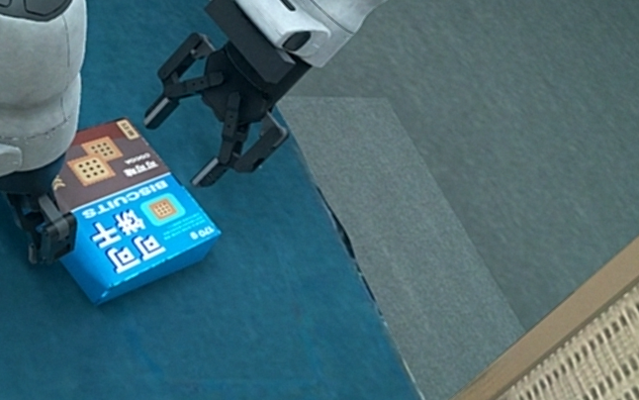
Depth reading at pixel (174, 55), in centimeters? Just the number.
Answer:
100.9
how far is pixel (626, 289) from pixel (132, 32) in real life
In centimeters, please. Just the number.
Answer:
60.5
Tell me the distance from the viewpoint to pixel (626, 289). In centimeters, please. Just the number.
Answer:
98.4
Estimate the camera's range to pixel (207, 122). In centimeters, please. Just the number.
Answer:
115.4
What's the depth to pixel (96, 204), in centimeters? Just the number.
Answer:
93.6
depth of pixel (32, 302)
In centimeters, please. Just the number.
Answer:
89.2
